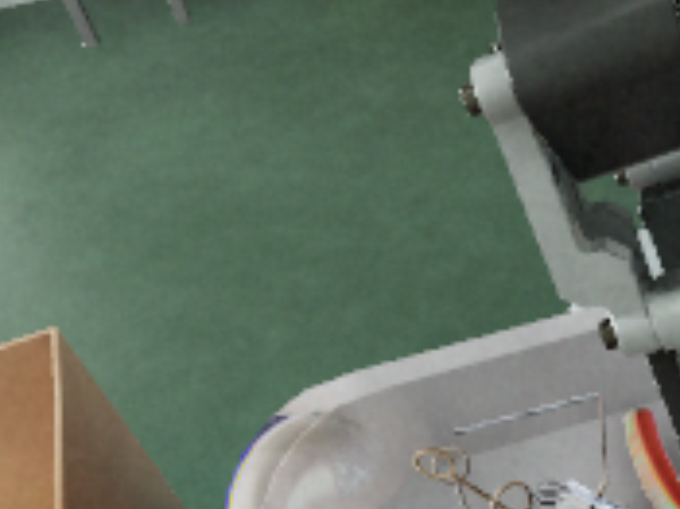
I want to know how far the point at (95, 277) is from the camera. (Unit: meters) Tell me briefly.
It's 1.69m away.
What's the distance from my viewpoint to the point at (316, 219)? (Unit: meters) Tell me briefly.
About 1.66m from the camera.
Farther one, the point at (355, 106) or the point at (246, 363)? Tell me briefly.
The point at (355, 106) sits farther back.
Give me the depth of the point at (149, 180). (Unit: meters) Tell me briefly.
That's 1.95m.
